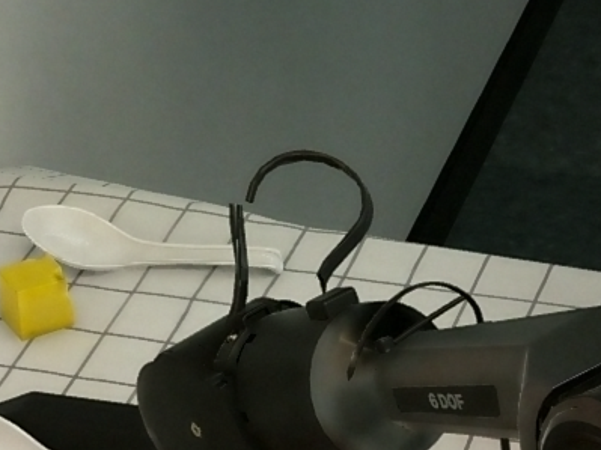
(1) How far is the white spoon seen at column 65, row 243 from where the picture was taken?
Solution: The estimated depth of the white spoon seen at column 65, row 243 from the camera is 1.81 m.
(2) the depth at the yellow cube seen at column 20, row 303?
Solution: From the look of it, the yellow cube seen at column 20, row 303 is 1.72 m from the camera.
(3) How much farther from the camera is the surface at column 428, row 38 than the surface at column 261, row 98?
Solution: How much farther the surface at column 428, row 38 is than the surface at column 261, row 98 from the camera: 0.57 m.
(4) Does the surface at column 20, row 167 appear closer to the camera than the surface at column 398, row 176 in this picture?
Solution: Yes.
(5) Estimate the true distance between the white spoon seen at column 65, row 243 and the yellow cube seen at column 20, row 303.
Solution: The distance from the white spoon seen at column 65, row 243 to the yellow cube seen at column 20, row 303 is 0.09 m.
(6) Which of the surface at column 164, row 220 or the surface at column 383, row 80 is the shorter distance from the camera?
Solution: Between the surface at column 164, row 220 and the surface at column 383, row 80, the one more in the foreground is the surface at column 164, row 220.
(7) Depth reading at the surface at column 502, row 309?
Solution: The camera is separated from the surface at column 502, row 309 by 1.75 m.
